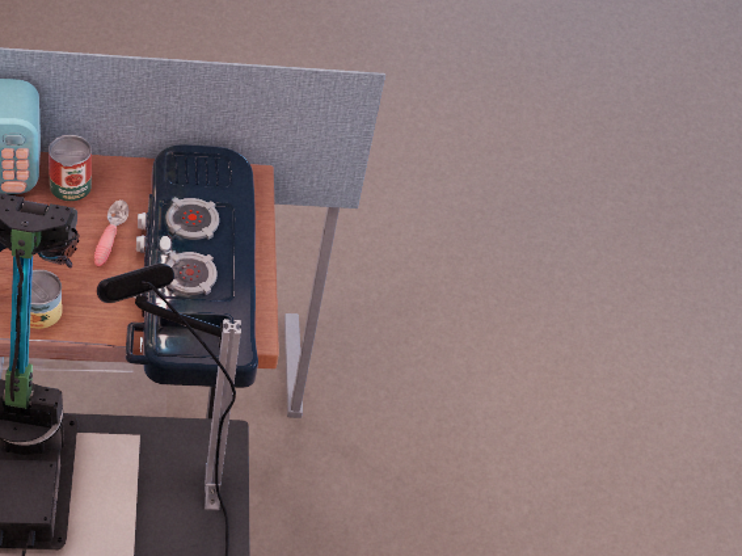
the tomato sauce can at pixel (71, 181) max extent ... 0.10 meters.
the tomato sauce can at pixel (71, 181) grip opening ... 0.07 meters.
